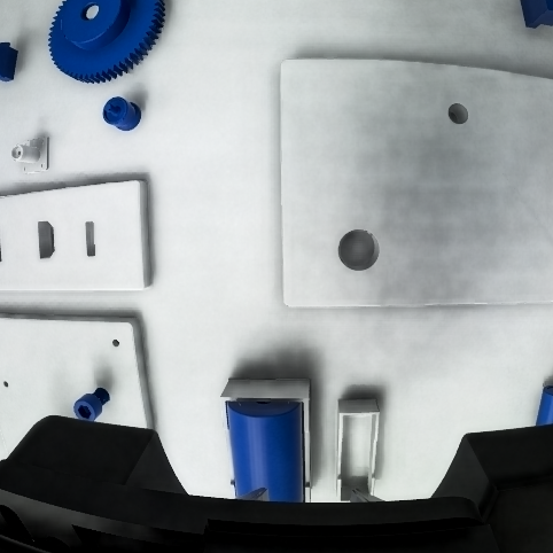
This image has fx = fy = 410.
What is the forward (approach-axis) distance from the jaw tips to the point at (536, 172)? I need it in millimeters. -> 60 mm from the fingertips.
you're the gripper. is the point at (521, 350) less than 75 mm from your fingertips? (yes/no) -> no
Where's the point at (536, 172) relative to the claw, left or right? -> Right, as far as I can tell.
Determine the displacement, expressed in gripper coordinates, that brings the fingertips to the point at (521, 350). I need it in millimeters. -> It's 106 mm to the right, 32 mm up and 57 mm forward in the gripper's frame.
